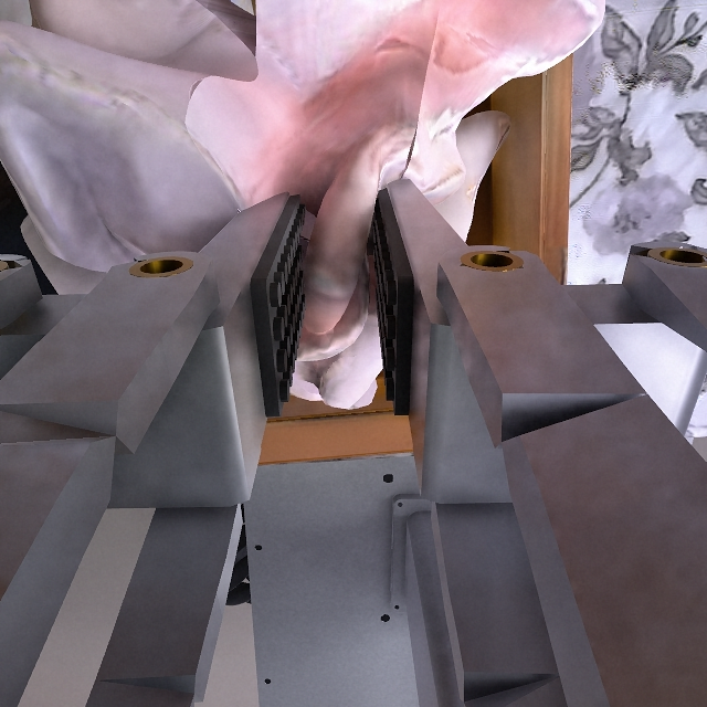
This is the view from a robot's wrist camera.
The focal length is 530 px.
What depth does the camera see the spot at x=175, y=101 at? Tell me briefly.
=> 8.5 centimeters.
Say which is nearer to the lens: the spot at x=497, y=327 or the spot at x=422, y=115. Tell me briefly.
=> Going with the spot at x=497, y=327.
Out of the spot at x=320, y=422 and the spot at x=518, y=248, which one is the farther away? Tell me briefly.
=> The spot at x=518, y=248 is further.
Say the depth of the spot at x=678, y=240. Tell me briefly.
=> The spot at x=678, y=240 sits about 42.1 centimeters away.
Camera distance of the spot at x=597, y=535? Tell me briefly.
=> Looks like 2.1 centimeters.
